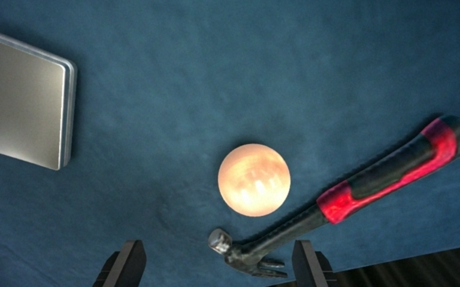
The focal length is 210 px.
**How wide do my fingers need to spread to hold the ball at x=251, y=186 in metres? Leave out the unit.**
0.058

